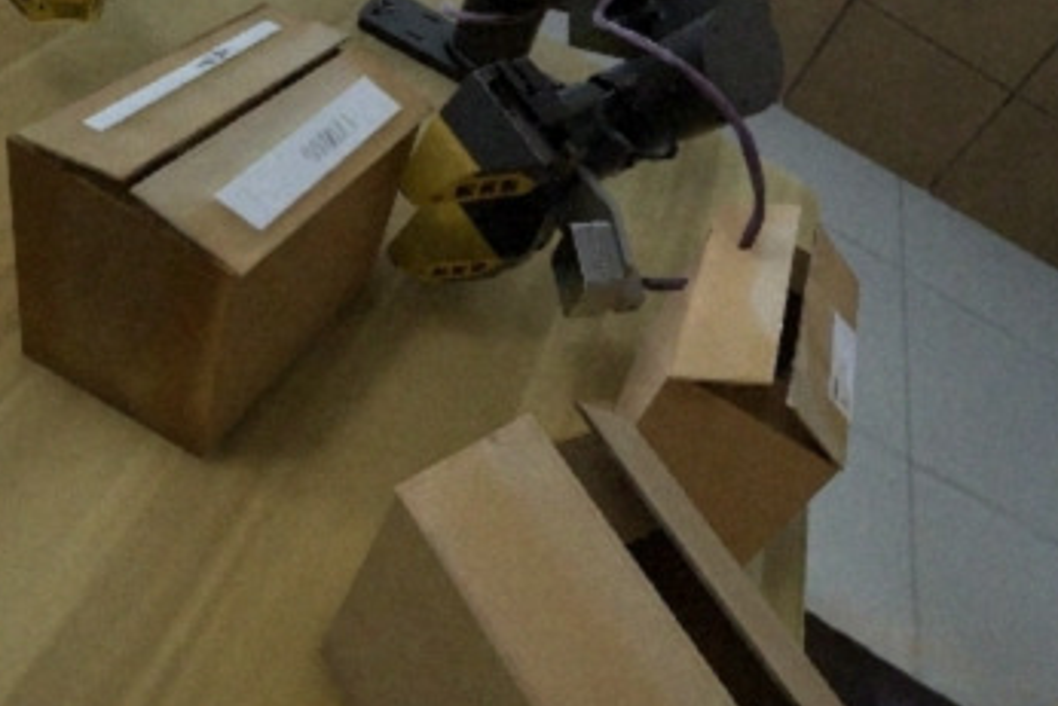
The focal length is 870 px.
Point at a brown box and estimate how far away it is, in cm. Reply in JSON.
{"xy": [285, 184], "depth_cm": 35.6}
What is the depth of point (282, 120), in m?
0.38
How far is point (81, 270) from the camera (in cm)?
35.1
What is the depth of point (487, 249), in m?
0.52
